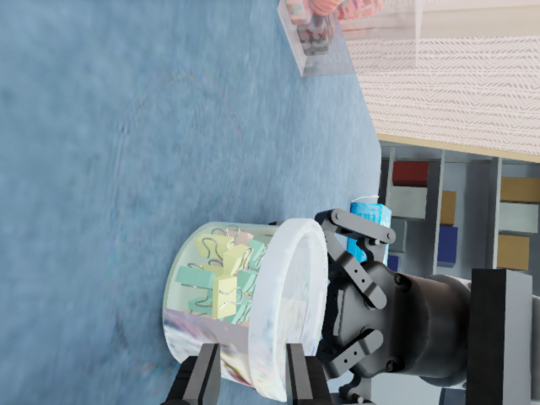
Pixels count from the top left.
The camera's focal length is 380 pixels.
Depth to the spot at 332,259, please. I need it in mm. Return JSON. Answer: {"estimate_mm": 267}
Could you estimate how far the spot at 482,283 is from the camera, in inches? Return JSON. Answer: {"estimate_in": 9.9}
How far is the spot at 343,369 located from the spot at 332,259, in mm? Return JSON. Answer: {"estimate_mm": 73}
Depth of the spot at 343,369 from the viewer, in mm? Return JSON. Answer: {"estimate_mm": 252}
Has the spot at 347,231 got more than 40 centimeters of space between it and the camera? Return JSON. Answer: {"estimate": false}
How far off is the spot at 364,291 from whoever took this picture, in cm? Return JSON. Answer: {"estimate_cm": 26.7}
